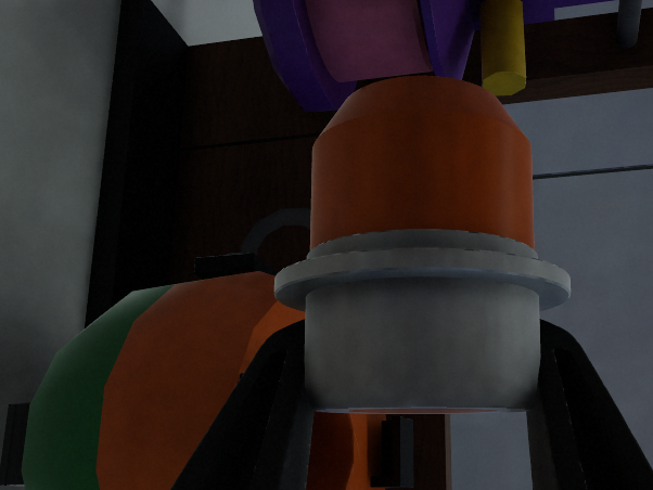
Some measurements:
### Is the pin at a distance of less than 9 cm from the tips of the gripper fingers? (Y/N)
N.

